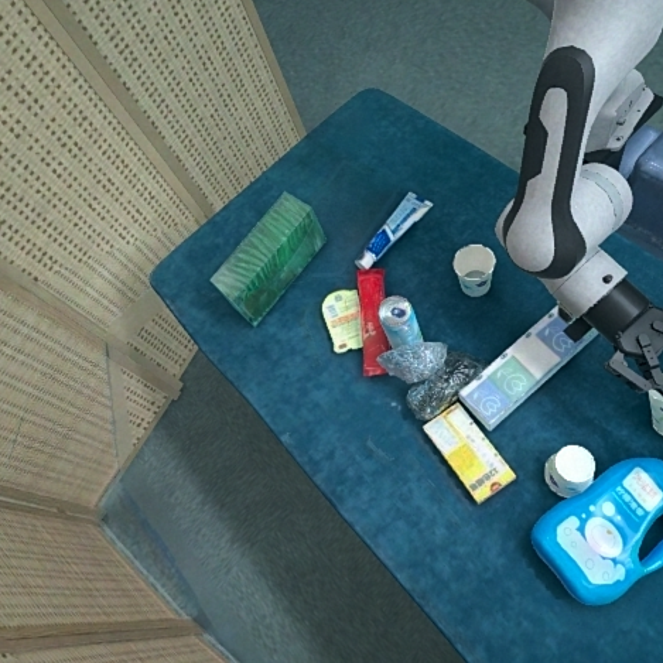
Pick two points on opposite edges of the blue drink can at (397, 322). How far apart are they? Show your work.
Real size: about 5.6 cm
Edge pixels: (383, 327), (415, 316)
Size in the image = sqrt((415 - 383)^2 + (327 - 316)^2) = 34 px
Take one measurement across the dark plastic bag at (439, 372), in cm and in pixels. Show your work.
Real size: about 11.7 cm
Edge pixels: (418, 342), (457, 398)
Size in the image = sqrt((457 - 418)^2 + (398 - 342)^2) = 68 px
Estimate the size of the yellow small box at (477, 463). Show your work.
Real size: about 14.8 cm
Edge pixels: (441, 414), (497, 490)
Size in the image = sqrt((497 - 441)^2 + (490 - 414)^2) = 94 px
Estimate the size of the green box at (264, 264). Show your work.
Real size: about 24.0 cm
Edge pixels: (231, 304), (312, 209)
Size in the image = sqrt((312 - 231)^2 + (304 - 209)^2) = 125 px
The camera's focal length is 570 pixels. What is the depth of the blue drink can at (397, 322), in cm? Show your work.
Distance = focal length * real size / size in the image = 570 * 5.6 / 34 = 93.9 cm
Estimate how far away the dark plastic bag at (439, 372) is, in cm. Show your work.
Distance = focal length * real size / size in the image = 570 * 11.7 / 68 = 98.1 cm
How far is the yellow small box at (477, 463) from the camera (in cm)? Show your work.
Distance = focal length * real size / size in the image = 570 * 14.8 / 94 = 89.7 cm
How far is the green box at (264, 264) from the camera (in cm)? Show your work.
Distance = focal length * real size / size in the image = 570 * 24.0 / 125 = 109.4 cm
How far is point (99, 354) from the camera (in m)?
1.629
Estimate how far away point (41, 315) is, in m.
1.416
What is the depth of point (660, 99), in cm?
111.2
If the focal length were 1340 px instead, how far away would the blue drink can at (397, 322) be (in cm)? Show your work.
Distance = focal length * real size / size in the image = 1340 * 5.6 / 34 = 220.7 cm
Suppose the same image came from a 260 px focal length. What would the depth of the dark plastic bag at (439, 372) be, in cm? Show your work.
Distance = focal length * real size / size in the image = 260 * 11.7 / 68 = 44.7 cm
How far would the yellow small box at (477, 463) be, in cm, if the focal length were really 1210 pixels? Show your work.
Distance = focal length * real size / size in the image = 1210 * 14.8 / 94 = 190.5 cm
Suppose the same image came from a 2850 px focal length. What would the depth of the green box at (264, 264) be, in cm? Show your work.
Distance = focal length * real size / size in the image = 2850 * 24.0 / 125 = 547.2 cm
